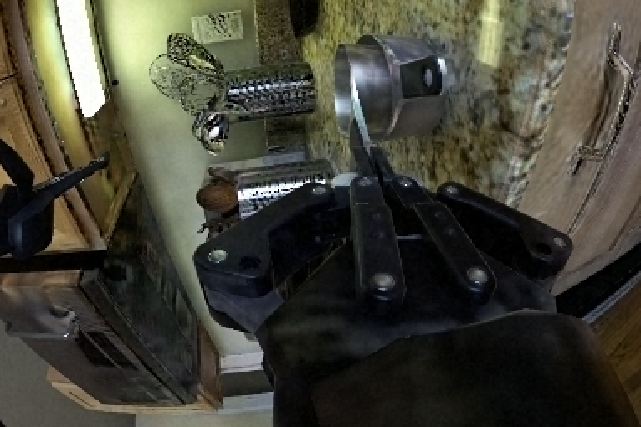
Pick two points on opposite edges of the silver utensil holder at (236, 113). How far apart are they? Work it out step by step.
Actual span ~ 11.1 cm
Edge pixels: (267, 65), (273, 118)
Apparent span = sqrt((273 - 267)**2 + (118 - 65)**2) = 53 px
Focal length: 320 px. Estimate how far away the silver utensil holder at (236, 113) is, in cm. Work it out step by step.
Depth = focal length * actual span / apparent span = 320 * 11.1 / 53 = 67.0 cm
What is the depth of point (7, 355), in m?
0.94
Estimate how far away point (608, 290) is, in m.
0.42
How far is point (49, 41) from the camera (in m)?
0.43
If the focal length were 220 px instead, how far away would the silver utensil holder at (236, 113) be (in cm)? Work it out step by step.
Depth = focal length * actual span / apparent span = 220 * 11.1 / 53 = 46.1 cm
